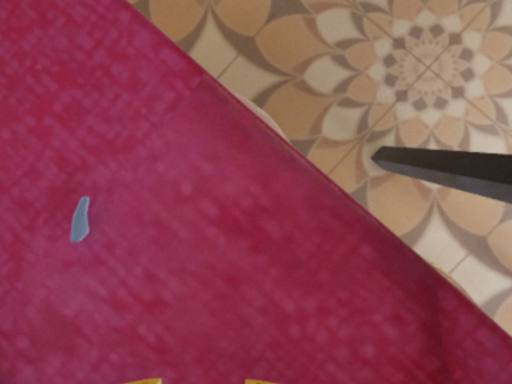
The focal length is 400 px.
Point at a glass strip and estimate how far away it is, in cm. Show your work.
Pixel: (83, 228)
Endpoints: (78, 241), (83, 196)
Span in pixels = √((83 - 78)² + (241 - 196)²) = 45 px
True span ≈ 2.7 cm
Distance from the camera = focal length · true span / span in pixels = 400 · 2.7 / 45 = 24.0 cm
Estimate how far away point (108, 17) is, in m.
0.244
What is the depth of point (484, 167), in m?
0.502
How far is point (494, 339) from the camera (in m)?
0.219
